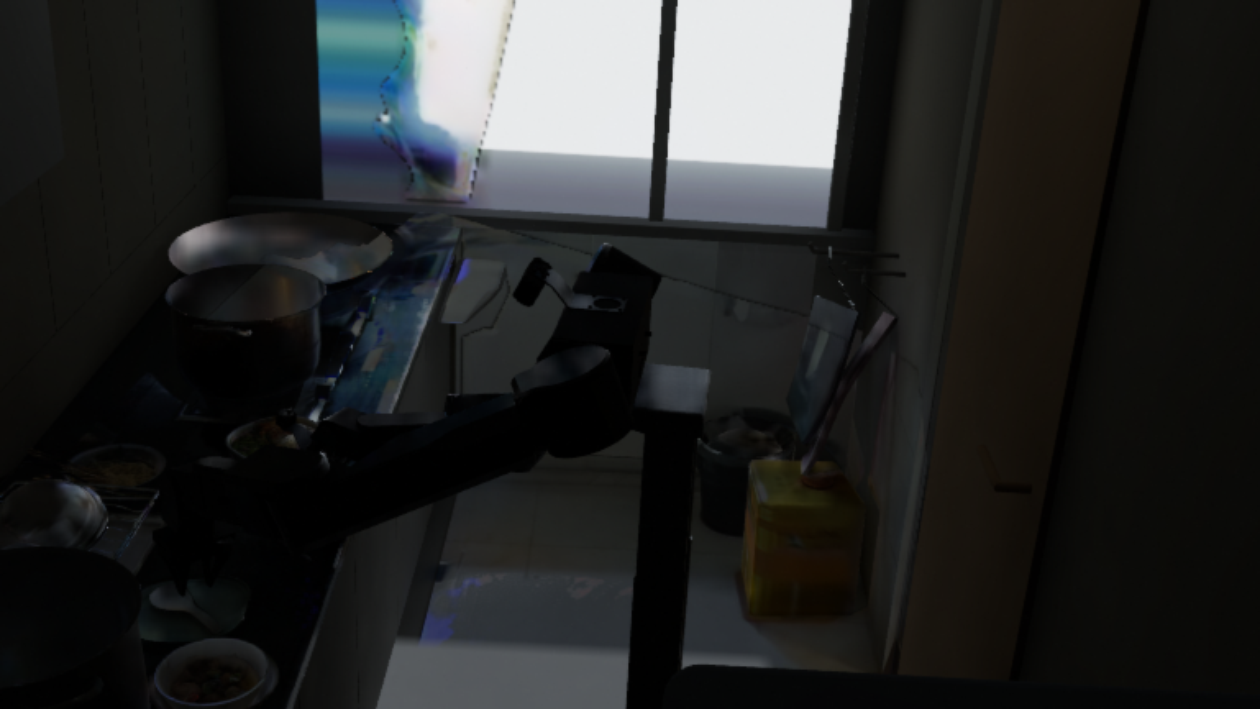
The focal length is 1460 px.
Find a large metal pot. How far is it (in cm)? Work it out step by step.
Pixel: (271, 340)
Edges: (172, 331), (319, 331)
Span in pixels = 319 - 172 = 147 px
Real span ~ 27.1 cm
Depth = focal length * real span / span in pixels = 1460 * 27.1 / 147 = 269.2 cm
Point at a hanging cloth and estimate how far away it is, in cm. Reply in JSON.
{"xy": [821, 383], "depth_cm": 362.9}
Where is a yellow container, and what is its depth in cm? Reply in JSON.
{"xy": [789, 507], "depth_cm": 351.7}
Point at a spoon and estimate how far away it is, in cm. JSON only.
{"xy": [184, 604], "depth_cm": 223.9}
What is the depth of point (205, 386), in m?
2.738
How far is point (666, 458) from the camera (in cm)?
206.4
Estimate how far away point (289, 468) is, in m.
1.847
